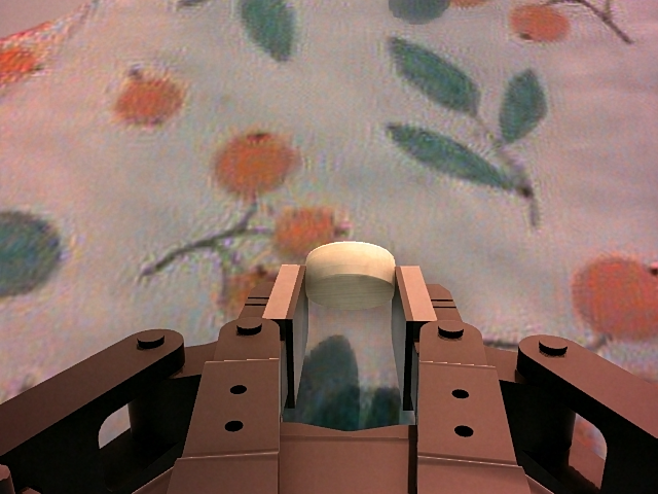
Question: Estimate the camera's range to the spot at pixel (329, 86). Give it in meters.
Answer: 0.210 m

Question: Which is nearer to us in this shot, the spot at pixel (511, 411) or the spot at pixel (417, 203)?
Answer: the spot at pixel (511, 411)

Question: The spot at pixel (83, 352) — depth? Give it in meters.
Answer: 0.168 m

